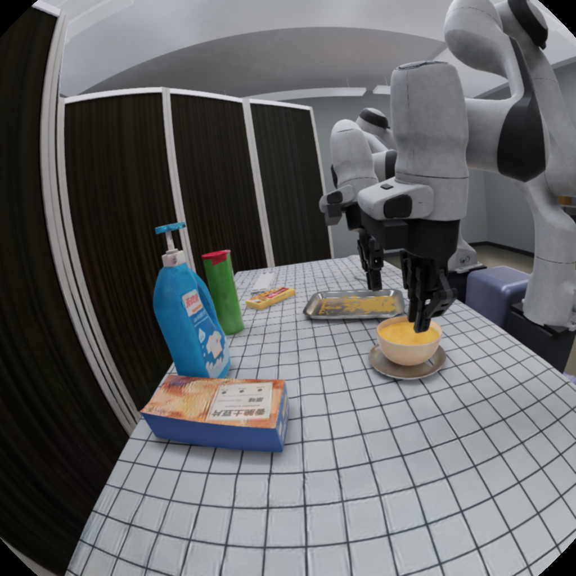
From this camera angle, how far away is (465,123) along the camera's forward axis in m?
0.18

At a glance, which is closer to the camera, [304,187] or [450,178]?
[450,178]

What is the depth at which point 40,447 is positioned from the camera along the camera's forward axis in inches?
11.36

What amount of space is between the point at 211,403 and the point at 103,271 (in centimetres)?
94.6

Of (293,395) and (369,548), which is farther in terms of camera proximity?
(293,395)

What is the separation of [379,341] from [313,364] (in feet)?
0.42

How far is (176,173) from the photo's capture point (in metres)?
1.07

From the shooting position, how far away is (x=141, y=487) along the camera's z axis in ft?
0.73

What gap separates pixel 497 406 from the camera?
0.26 meters

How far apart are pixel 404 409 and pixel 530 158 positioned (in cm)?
35.0

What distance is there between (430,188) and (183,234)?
3.679 feet

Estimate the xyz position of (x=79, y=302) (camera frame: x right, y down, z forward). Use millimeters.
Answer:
(-500, 36, 491)

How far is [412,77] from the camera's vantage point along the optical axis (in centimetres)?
17.5

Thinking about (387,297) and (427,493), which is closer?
(427,493)

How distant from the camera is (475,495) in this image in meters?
0.16

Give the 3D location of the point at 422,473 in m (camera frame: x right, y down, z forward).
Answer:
(0.145, 0.200, 0.209)

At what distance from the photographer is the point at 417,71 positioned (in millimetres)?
170
